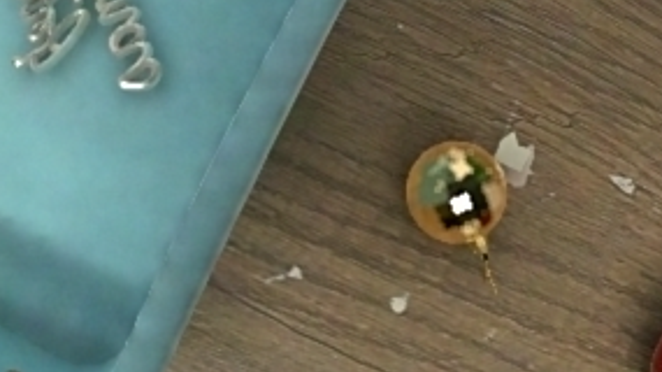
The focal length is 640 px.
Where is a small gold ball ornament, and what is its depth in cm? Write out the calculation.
Pixel: (454, 180)
Edges: (435, 239), (499, 166)
Size in pixels = sqrt((499 - 435)^2 + (239 - 166)^2) = 97 px
Real size: about 2.8 cm
Distance = focal length * real size / size in pixels = 640 * 2.8 / 97 = 18.5 cm
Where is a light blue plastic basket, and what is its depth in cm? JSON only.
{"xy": [26, 184], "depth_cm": 19.3}
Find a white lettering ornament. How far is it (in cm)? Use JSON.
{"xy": [40, 31], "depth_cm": 19.3}
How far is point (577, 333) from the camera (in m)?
0.201
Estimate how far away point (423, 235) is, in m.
0.201
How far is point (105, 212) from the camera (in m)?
0.193
